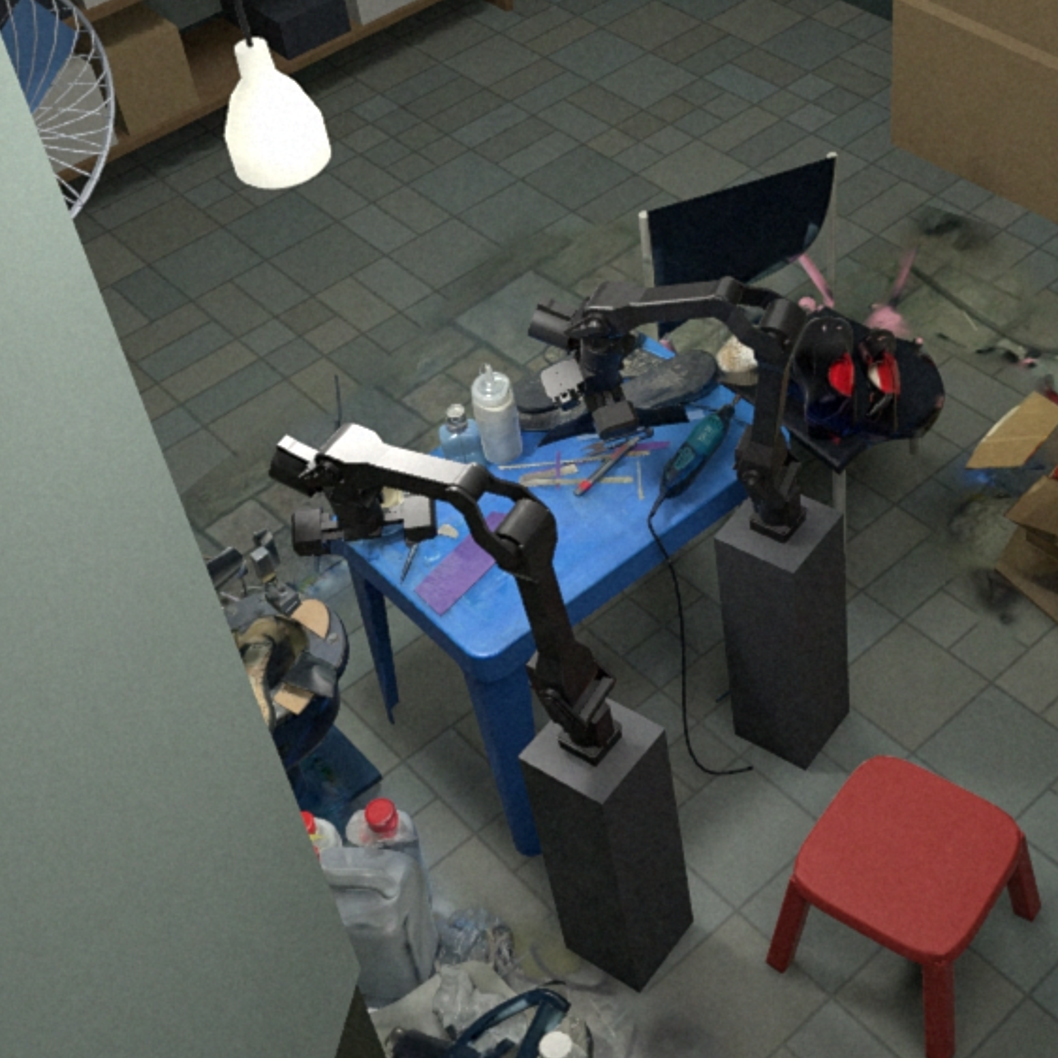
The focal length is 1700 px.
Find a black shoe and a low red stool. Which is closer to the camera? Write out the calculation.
Black shoe: pixel (829, 412), depth ≈ 287.0 cm
Low red stool: pixel (878, 857), depth ≈ 236.6 cm
Compare the depths: 236.6 < 287.0
Answer: low red stool
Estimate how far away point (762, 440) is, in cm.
238.7
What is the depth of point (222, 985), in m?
1.28
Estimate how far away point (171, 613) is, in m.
1.17
